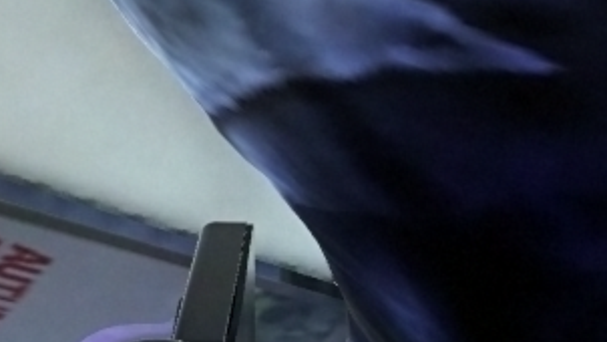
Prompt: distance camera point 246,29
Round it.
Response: 10 cm

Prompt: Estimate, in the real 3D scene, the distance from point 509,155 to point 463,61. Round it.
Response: 1 cm

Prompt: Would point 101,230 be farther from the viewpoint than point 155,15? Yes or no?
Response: yes

